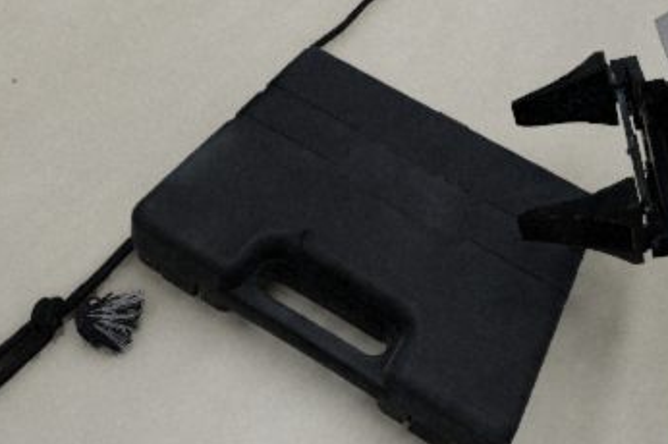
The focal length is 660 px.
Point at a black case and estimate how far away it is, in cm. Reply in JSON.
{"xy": [309, 178], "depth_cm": 45.0}
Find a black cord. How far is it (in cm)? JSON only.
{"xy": [107, 331], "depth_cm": 40.2}
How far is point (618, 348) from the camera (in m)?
0.487
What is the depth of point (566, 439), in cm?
43.4
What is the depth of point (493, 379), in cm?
38.6
